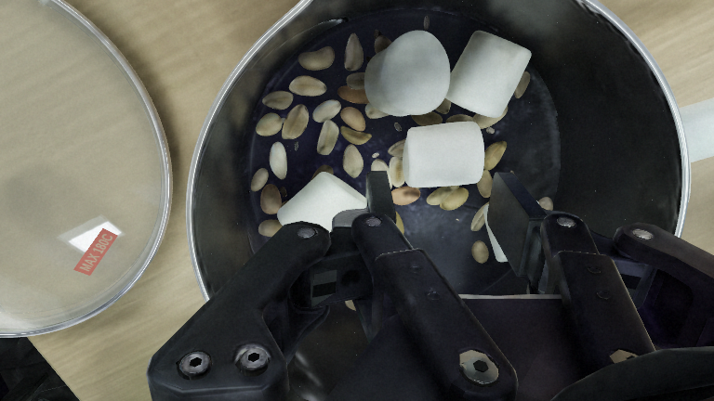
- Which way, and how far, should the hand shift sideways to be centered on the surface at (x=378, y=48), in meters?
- Roughly 0.020m to the left.
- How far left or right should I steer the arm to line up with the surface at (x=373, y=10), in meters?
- That's 0.022m to the left.
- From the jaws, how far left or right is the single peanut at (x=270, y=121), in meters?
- That's 0.069m to the left.
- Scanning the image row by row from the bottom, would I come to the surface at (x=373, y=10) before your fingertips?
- No.
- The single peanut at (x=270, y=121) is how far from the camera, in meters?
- I'd say 0.203m.
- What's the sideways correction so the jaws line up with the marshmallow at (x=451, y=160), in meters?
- Should be 0.009m to the right.
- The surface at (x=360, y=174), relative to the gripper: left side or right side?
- From what I can see, left.
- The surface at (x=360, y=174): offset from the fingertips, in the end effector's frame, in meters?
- Move 0.028m to the left, 0.012m down and 0.046m forward.
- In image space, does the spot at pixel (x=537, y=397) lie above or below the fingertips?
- The spot at pixel (x=537, y=397) appears below the fingertips in the photo.
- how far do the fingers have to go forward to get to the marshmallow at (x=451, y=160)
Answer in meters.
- Approximately 0.018m.
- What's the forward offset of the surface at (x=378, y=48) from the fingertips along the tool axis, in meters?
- 0.050m more.
